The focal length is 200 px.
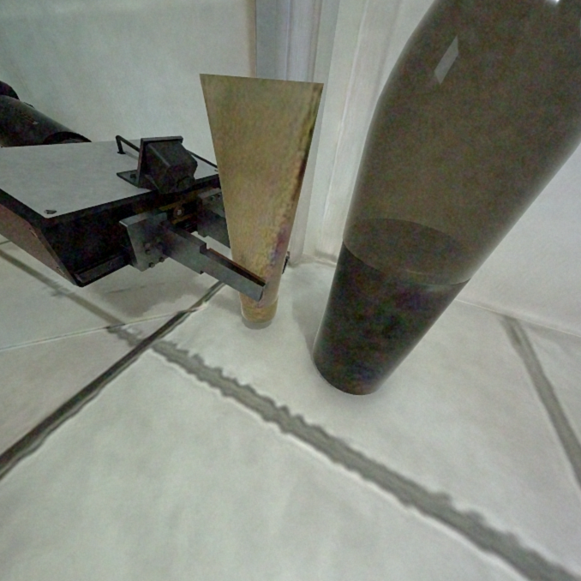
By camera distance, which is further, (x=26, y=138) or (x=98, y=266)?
(x=26, y=138)

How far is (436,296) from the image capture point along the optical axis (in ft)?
0.271

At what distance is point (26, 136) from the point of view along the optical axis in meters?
0.150

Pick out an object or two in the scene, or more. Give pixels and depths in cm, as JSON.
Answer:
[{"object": "grey-brown bottle", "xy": [462, 125], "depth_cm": 4.8}, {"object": "beige tube", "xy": [278, 111], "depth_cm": 8.7}]

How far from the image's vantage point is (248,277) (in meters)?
0.130

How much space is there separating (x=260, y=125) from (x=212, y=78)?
3.1 centimetres

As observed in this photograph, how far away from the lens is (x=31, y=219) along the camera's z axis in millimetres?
96

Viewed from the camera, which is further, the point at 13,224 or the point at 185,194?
the point at 185,194

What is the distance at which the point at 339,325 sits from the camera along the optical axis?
118 millimetres

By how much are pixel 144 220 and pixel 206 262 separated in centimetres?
4.2

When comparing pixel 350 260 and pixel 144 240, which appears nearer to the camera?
pixel 350 260

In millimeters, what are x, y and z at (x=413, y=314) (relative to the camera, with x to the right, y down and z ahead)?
(56, 11, 90)

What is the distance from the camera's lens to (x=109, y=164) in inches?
5.60

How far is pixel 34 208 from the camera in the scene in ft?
0.329

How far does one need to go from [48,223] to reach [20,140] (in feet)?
0.430

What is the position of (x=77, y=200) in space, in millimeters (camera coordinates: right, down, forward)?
(-116, -49, 112)

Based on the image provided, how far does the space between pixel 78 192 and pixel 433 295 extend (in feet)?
0.629

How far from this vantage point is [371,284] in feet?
0.292
